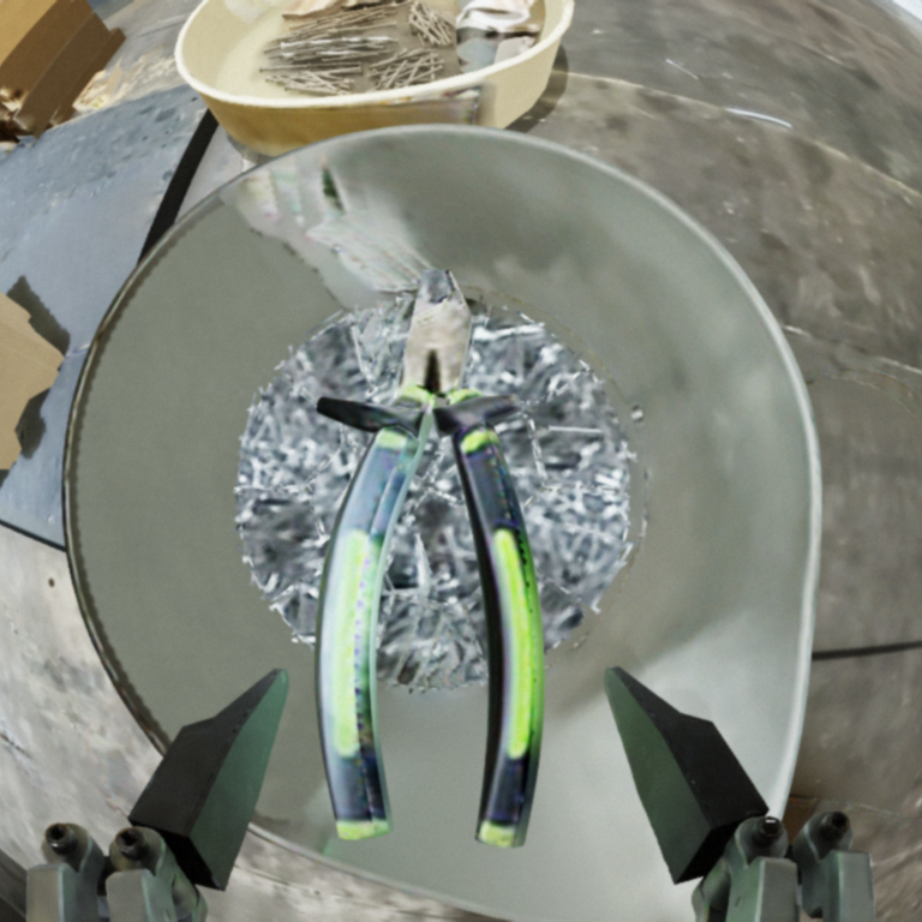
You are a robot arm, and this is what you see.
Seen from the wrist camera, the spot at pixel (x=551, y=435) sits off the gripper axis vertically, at 48 mm up.
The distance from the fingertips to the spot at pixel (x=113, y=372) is 144 mm.
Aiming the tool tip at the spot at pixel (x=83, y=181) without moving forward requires 268 mm left and 229 mm up.
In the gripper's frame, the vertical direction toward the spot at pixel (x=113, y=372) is up.
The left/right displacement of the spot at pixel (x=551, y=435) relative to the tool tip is 43 mm right.
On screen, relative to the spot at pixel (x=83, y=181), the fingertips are lower.
